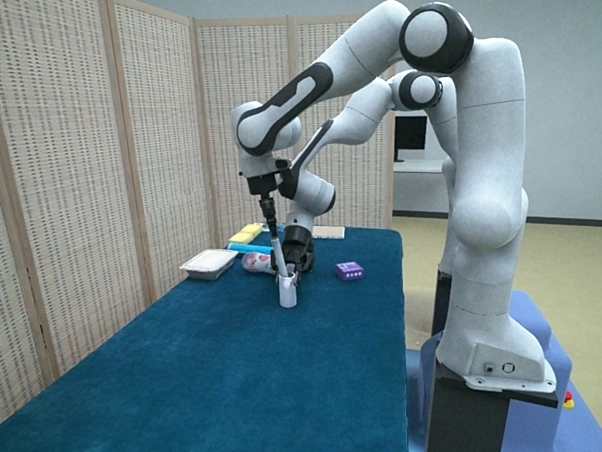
[request] The long tube at (276, 248) vs the purple box at (346, 268): is the first one nearer the camera?
[reply] yes
[request] How far from the camera would you say the white hollow cylinder at (288, 296) is? Answer in centimeters.
[reply] 104.2
[request] Is it the food box at (203, 275) or point (366, 122) that's farther from the camera?
[reply] food box at (203, 275)
